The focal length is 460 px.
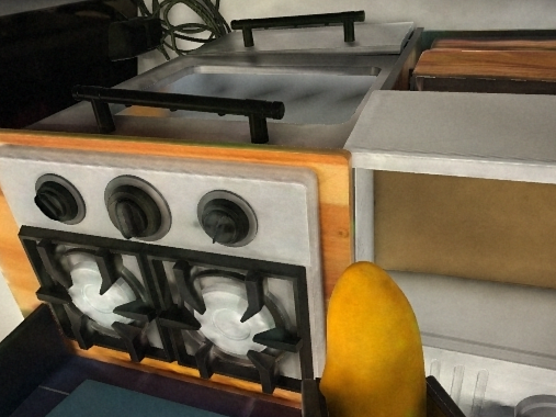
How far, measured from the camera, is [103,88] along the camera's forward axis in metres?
0.433

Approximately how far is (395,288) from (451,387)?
1.002 feet

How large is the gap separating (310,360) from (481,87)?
418mm

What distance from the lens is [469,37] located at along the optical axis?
2.324 ft

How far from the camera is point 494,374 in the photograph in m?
0.356

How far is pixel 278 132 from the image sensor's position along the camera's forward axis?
0.413 meters

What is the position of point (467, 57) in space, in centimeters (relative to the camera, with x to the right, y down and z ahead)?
(22.7, -18.0, 54.1)

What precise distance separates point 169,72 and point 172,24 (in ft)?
1.144

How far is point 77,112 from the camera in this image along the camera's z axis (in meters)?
0.518

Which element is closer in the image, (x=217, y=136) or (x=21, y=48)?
(x=217, y=136)

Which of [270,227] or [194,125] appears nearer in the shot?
[270,227]

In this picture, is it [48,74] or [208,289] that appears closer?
[208,289]

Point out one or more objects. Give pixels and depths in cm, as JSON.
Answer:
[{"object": "oven drawer", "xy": [379, 33], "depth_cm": 68.6}, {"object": "stove knob", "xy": [145, 214], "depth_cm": 36.3}]

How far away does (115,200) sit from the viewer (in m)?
0.362

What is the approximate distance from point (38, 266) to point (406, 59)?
479mm

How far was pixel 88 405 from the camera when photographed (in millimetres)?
455

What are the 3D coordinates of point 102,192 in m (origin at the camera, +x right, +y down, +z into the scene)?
(-0.143, -0.013, 0.386)

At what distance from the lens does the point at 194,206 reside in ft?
1.176
